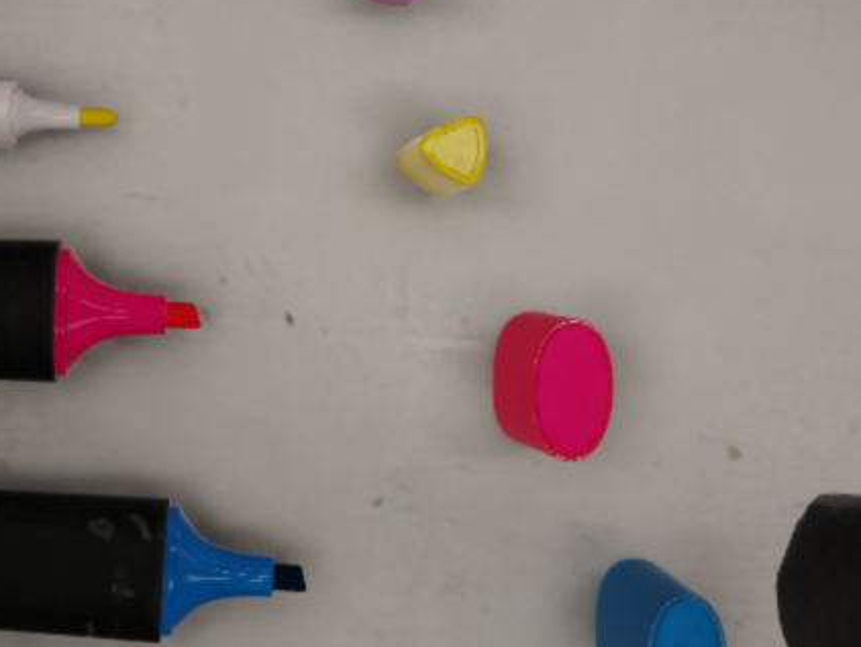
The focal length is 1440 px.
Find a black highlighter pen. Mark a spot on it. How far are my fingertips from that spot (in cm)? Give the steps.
Where the fingertips would meet: pixel (152, 471), depth ≈ 9.2 cm
Black highlighter pen: pixel (105, 562), depth ≈ 27.2 cm
Forward = object depth − fingertip depth = 27.2 − 9.2 = 18.0 cm
Right of the fingertips ≈ -2.1 cm
Down from the fingertips ≈ 4.7 cm
Total distance = √(forward² + right² + down²) = √(18.0² + (-2.1)² + 4.7²) = 18.7 cm
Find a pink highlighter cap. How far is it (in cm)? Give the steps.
Position in the image: (549, 403)
Edge pixels: (553, 314), (553, 456)
Apparent span = 456 − 314 = 142 px
Real span ≈ 2.6 cm
Distance from the camera = focal length × real span / apparent span = 1440 × 2.6 / 142 = 26.4 cm
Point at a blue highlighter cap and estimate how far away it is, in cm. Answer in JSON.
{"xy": [635, 639], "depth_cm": 26.8}
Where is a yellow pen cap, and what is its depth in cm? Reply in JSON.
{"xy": [447, 145], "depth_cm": 26.4}
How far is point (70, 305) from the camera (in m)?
0.275
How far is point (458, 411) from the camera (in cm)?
29.3
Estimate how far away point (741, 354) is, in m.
0.296
